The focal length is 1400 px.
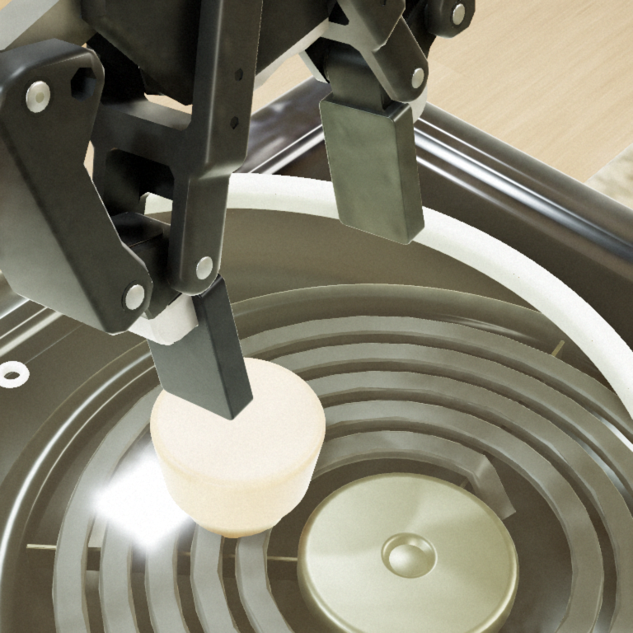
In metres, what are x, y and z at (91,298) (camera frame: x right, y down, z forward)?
(-0.040, -0.003, 0.250)

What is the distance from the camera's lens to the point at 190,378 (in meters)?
0.302

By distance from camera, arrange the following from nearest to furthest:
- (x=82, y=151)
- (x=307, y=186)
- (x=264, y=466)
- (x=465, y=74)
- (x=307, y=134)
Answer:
(x=82, y=151), (x=264, y=466), (x=307, y=186), (x=307, y=134), (x=465, y=74)

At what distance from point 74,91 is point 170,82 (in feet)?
0.087

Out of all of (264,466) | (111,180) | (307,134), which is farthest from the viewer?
(307,134)

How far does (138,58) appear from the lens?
0.250 meters

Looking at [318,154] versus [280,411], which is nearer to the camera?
[280,411]

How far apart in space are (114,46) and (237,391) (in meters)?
0.085

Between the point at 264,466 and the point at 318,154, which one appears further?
the point at 318,154

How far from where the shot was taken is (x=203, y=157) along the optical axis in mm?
258

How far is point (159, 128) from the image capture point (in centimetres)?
26.4

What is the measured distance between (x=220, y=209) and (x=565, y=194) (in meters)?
0.236

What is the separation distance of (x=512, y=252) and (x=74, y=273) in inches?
8.47

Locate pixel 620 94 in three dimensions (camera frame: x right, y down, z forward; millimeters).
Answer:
(459, -335, 2114)

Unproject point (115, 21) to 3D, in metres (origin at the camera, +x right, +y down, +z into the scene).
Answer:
(-0.034, -0.050, 0.238)

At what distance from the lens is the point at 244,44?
25.5 cm

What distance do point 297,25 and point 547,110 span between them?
6.063ft

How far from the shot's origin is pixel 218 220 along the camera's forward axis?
10.68 inches

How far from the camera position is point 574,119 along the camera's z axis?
81.16 inches

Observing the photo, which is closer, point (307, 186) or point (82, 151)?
point (82, 151)

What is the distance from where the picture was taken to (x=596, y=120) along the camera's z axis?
2.063 m

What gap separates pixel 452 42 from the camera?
2192mm

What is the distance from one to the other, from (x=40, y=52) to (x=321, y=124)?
0.284 meters
